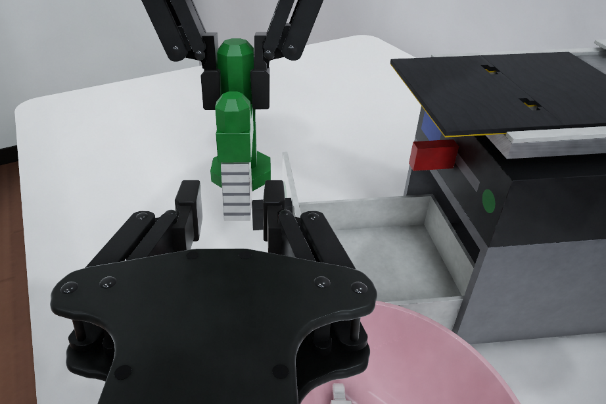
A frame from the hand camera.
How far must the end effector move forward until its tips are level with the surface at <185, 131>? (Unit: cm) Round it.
37 centimeters

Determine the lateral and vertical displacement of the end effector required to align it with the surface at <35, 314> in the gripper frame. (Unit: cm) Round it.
left by 16 centimeters; down by 16 centimeters

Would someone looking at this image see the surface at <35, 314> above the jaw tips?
no

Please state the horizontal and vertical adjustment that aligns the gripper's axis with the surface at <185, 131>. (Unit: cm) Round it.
left by 9 centimeters; down by 12 centimeters

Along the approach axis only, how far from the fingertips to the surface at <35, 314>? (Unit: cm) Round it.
10 centimeters

